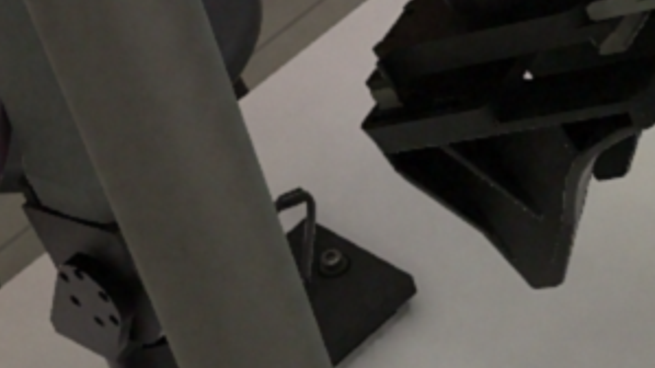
- Verify: the surface at (331, 82) has smaller depth from the camera than the surface at (616, 294).
(1) No
(2) Yes
- (1)
- Estimate the distance that separates the surface at (377, 128) and the surface at (261, 345).
(1) 0.215 metres
(2) 0.351 metres
- (2)
- distance camera the surface at (261, 345)
(1) 0.651 metres
(2) 0.301 metres
- (2)
- From where the camera stands, is the surface at (380, 158) or the surface at (377, 128) closer?
(1) the surface at (380, 158)
(2) the surface at (377, 128)
- (2)
- Depth of the surface at (531, 187) from the viewer?
(1) 4.816 metres
(2) 2.488 metres
(3) 1.285 metres
(4) 0.664 metres
- (4)
